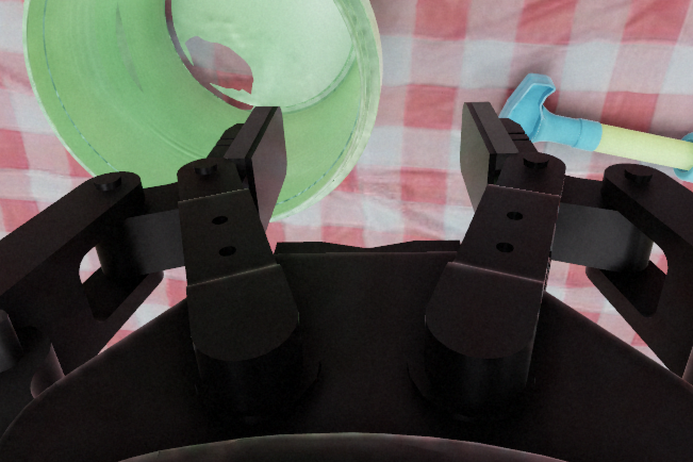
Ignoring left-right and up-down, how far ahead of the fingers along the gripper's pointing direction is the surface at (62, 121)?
7.1 centimetres
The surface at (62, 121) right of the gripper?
no
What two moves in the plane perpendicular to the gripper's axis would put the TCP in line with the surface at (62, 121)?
left: 13.4 centimetres / down: 2.4 centimetres
